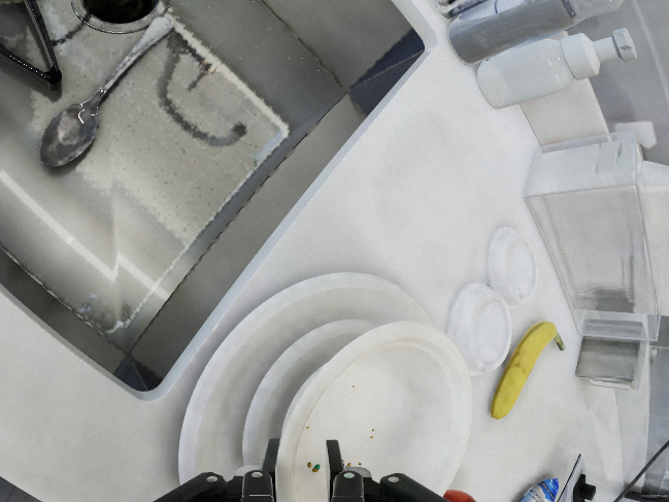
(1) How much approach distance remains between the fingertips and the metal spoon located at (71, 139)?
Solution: about 114 millimeters
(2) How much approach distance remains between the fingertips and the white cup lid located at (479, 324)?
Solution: about 131 millimeters
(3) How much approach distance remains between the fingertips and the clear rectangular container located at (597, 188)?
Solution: about 136 millimeters
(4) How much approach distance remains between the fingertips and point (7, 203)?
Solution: about 83 millimeters
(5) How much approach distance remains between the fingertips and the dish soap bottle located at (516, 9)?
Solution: about 76 millimeters
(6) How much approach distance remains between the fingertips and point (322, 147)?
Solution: about 153 millimeters
